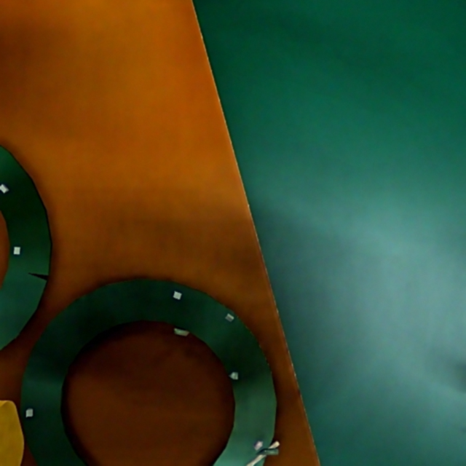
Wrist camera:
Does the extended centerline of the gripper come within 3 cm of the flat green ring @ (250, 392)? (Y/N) Y
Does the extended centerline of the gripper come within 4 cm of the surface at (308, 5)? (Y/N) N
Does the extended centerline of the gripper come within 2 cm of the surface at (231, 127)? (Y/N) N
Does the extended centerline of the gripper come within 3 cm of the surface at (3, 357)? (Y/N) N
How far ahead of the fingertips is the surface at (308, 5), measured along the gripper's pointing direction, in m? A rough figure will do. 0.13 m along the approach axis.
